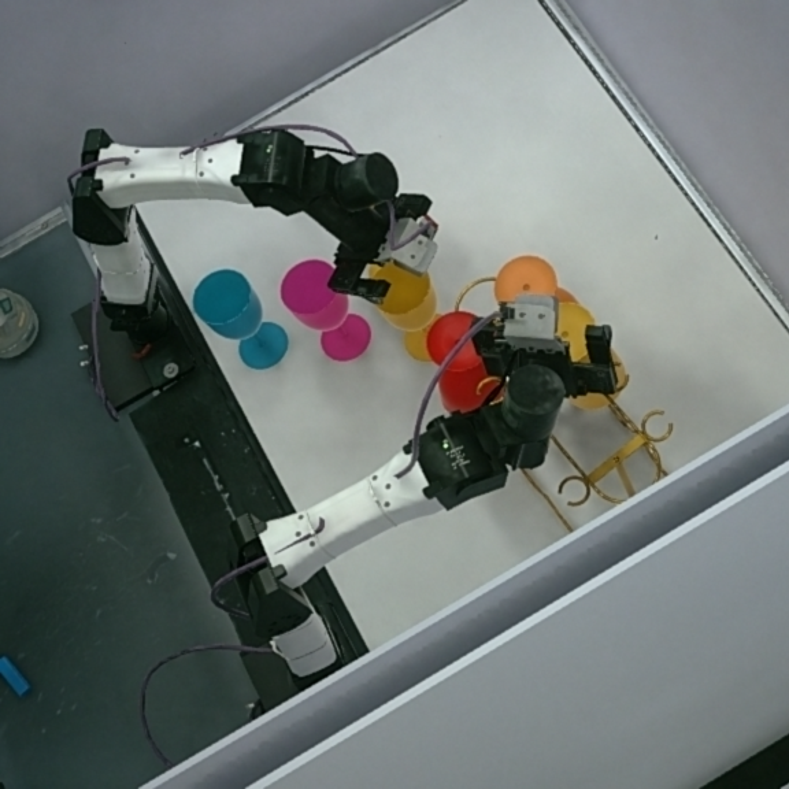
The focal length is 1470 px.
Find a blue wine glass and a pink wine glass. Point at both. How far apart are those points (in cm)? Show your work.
Blue wine glass: at (218, 289), depth ~ 201.9 cm
Pink wine glass: at (310, 303), depth ~ 202.7 cm
Gap in the image plane ~ 12.7 cm
Depth gap = 202.7 - 201.9 = 0.8 cm
Total distance = sqrt(gap in the image plane**2 + depth gap**2) = sqrt(12.7**2 + 0.8**2) = 12.7 cm
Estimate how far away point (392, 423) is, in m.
2.04
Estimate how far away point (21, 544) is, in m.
2.07
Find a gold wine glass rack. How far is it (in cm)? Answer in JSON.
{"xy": [623, 454], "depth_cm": 160.2}
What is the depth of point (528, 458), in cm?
151.2
